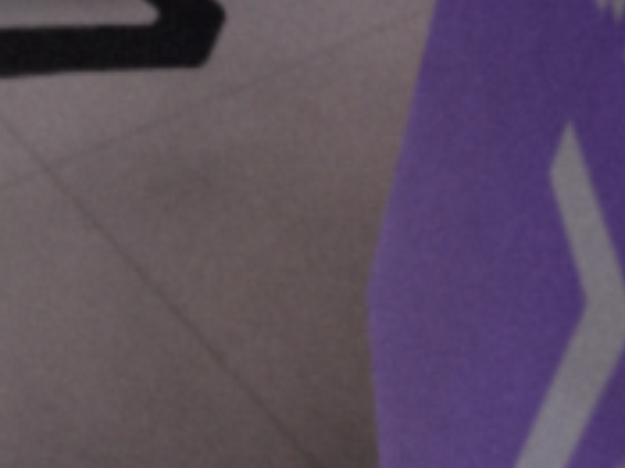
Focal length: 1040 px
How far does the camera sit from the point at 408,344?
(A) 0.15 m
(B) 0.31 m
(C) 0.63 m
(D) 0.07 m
B

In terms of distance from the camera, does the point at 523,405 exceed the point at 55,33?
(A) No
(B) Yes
A

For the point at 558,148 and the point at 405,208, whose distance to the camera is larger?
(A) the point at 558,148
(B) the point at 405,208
B

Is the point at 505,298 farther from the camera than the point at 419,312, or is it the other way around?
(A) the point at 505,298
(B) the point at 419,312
B

